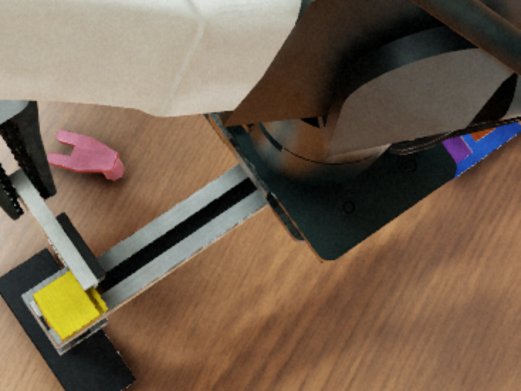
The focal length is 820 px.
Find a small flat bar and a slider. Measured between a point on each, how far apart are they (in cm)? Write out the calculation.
Small flat bar: at (71, 258), depth ≈ 36.3 cm
Slider: at (71, 317), depth ≈ 35.9 cm
Difference across the image ≈ 2.6 cm
Depth difference = 36.3 - 35.9 = 0.4 cm
Distance = √(difference across the image² + depth difference²) = √(2.6² + 0.4²) = 2.6 cm
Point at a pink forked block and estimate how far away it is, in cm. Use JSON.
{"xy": [84, 150], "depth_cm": 52.0}
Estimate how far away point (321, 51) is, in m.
0.157
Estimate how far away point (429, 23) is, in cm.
15.3
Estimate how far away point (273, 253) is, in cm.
53.7
